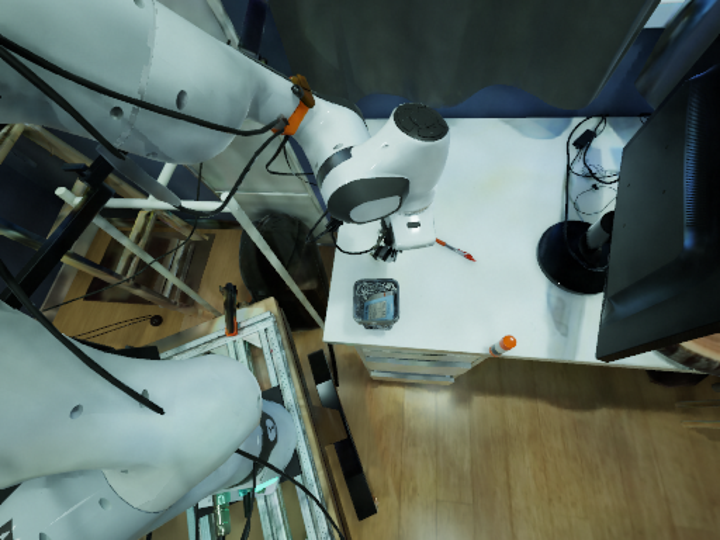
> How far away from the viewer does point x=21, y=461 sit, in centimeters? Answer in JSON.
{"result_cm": 21.3}
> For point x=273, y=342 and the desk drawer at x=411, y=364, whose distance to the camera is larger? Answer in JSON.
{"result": "desk drawer at x=411, y=364"}
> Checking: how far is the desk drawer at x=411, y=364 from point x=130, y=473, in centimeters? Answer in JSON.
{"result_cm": 83.1}
